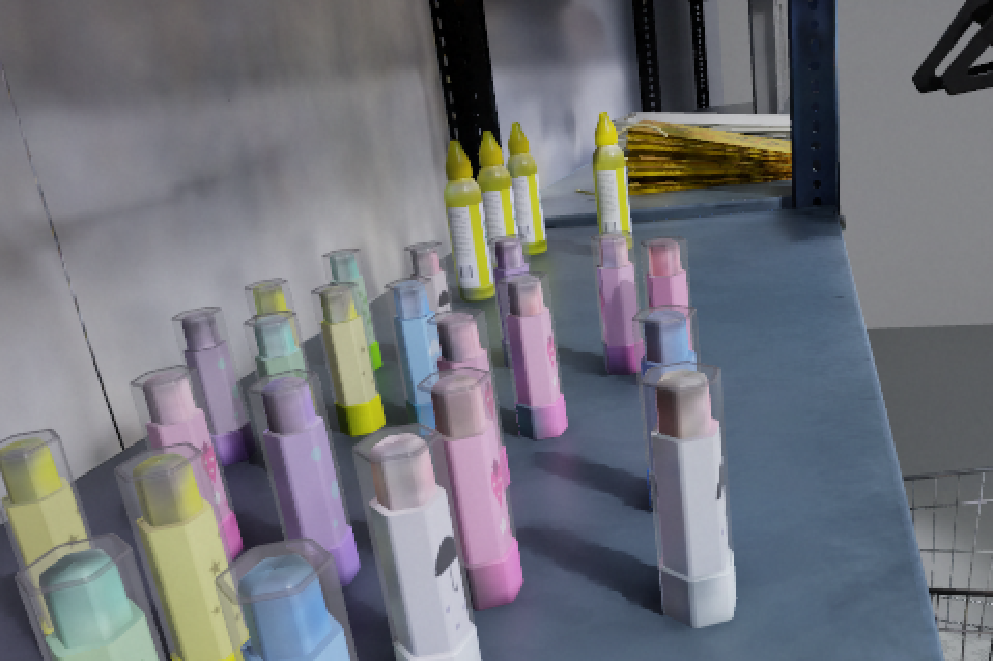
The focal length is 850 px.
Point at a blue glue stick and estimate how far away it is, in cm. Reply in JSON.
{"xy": [320, 659], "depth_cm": 16.1}
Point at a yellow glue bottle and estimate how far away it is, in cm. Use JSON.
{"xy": [604, 193], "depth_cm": 74.7}
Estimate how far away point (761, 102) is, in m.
2.031
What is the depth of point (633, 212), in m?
0.939
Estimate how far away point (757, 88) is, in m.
2.024
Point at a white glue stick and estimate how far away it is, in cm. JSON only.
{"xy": [442, 628], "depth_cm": 22.3}
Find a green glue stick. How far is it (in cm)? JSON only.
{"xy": [92, 628], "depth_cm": 17.3}
